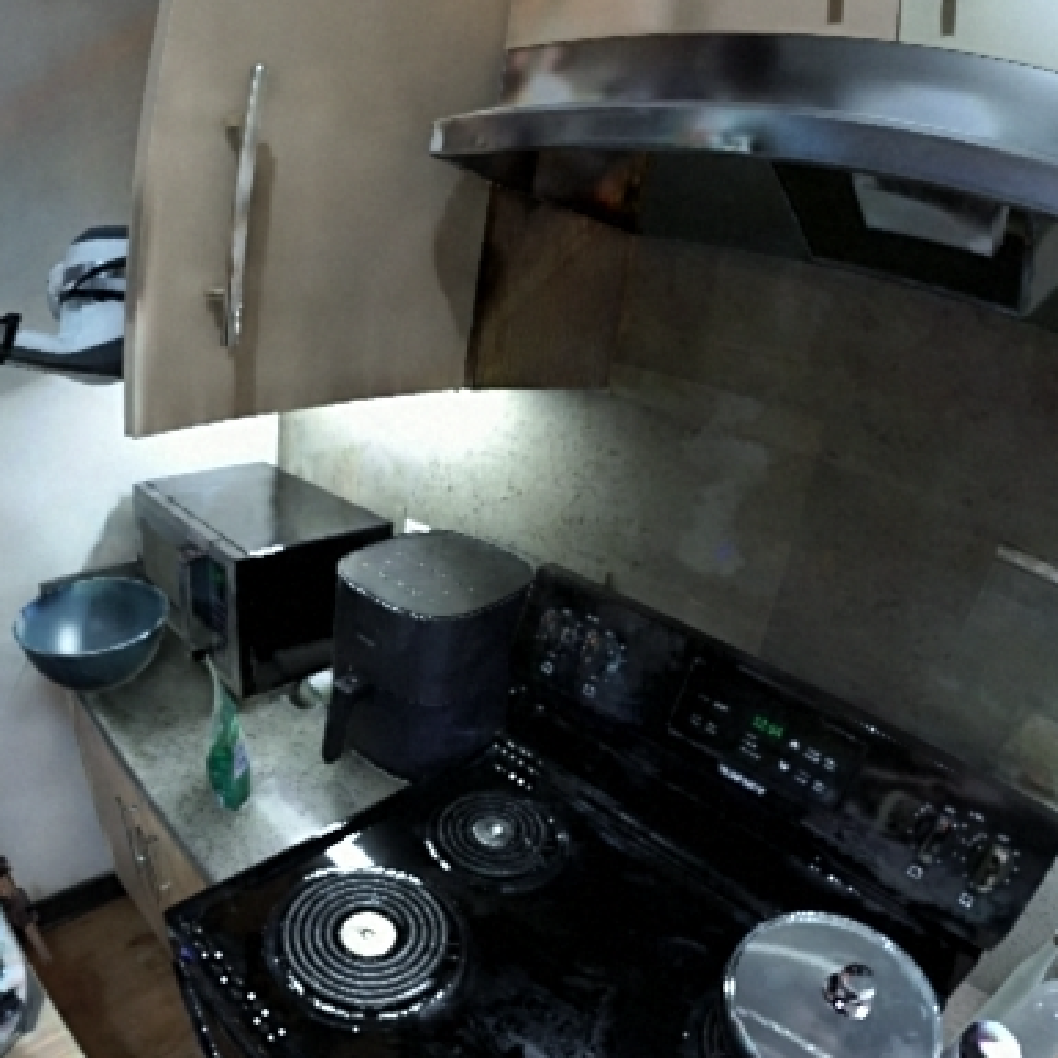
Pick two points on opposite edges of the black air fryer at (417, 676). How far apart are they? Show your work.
True size ≈ 40.3 cm
Edge pixels: (400, 779), (443, 530)
Size in the image = √((443 − 400)² + (779 − 530)²) = 253 px
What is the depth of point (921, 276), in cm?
58.8
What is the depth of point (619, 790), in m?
0.944
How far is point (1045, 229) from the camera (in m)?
0.485
